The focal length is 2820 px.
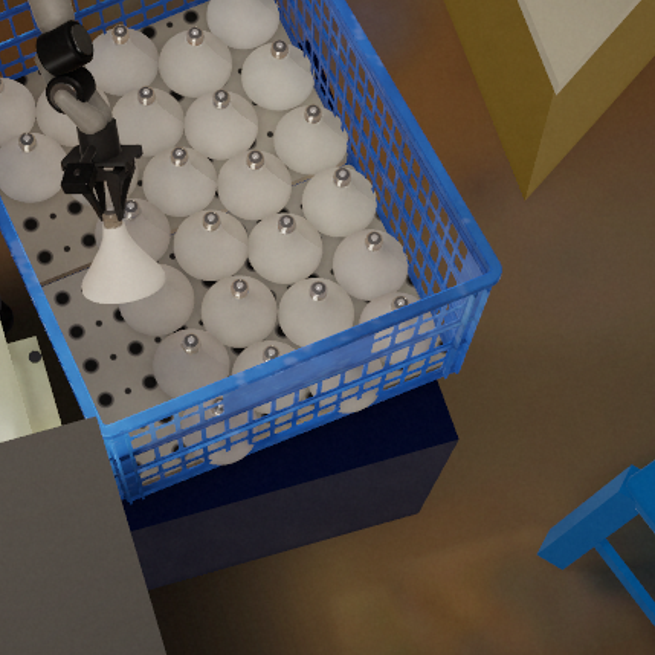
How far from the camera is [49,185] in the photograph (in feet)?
14.852

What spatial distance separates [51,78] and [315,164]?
2.496 feet

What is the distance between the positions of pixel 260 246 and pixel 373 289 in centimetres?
19.2

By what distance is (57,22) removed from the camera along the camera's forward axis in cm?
386.7

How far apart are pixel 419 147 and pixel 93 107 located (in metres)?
0.542

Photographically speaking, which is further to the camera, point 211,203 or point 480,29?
point 480,29

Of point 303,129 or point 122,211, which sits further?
point 303,129

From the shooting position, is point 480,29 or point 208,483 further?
point 480,29

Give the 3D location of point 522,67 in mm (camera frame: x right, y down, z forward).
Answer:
(334, -443, 4819)

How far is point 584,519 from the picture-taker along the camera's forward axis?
15.174 ft

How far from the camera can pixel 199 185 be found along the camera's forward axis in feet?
14.823

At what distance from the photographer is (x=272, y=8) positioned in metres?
4.650

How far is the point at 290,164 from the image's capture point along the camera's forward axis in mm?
4568

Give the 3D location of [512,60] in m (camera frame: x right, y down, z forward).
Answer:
(0.319, -0.462, 4.874)

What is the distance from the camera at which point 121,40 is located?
4528mm

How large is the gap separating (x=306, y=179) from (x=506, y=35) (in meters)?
0.511

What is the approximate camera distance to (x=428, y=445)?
4444 millimetres
